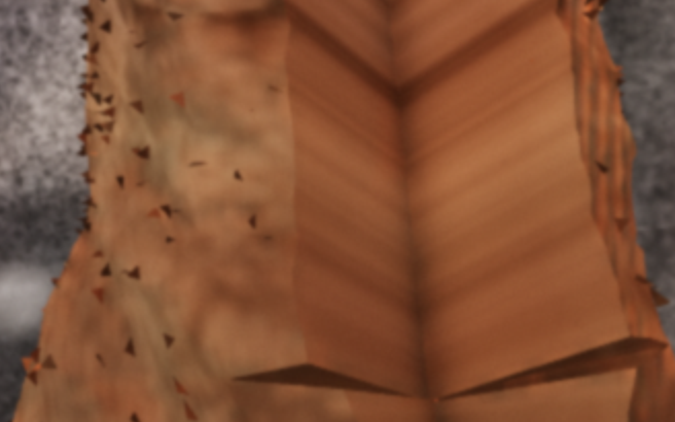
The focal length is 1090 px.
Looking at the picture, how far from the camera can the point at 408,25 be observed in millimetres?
113

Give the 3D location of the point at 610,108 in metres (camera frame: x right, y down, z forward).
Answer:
(0.027, -0.010, 0.109)

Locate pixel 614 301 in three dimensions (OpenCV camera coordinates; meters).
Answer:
(0.026, 0.008, 0.103)

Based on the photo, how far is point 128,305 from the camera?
107mm

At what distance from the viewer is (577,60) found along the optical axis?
10.5 centimetres

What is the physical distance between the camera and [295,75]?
0.329 ft

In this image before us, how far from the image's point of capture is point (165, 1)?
0.340 feet

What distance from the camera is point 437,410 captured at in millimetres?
114

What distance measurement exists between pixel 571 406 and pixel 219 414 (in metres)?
0.03

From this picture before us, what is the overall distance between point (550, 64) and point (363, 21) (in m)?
0.02

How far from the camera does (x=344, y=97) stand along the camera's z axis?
0.349 feet

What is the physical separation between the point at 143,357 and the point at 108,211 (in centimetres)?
1.6

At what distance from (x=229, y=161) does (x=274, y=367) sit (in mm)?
19

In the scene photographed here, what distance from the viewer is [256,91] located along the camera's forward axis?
3.91 inches

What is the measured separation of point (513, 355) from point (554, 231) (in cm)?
1.3

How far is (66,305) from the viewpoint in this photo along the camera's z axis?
0.12m

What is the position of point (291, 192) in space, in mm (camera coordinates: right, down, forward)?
(-4, -2, 99)

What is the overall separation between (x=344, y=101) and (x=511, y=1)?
0.063 ft
